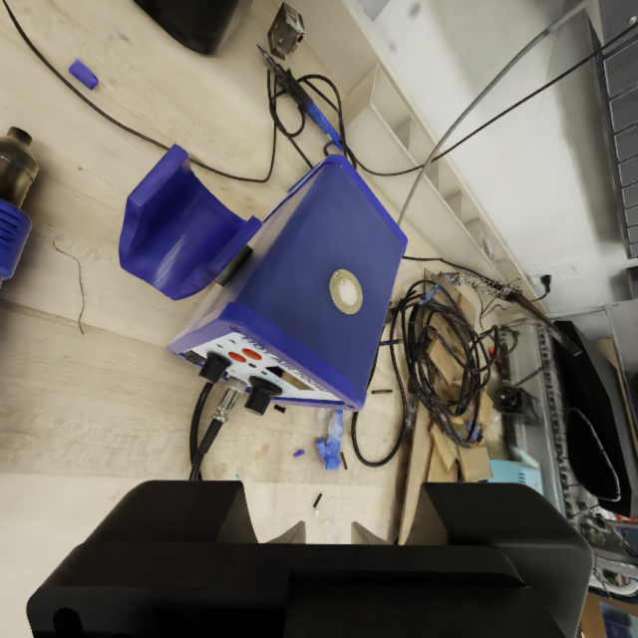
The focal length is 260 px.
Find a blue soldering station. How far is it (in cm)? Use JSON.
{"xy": [252, 331], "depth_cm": 11.2}
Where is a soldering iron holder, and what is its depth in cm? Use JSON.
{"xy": [502, 295], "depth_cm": 48.0}
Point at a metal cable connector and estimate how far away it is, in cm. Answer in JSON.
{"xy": [228, 396], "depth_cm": 20.3}
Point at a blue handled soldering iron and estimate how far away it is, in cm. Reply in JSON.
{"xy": [308, 102], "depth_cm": 36.4}
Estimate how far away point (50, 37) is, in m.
0.199
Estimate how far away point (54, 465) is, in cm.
16.1
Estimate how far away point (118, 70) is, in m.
0.226
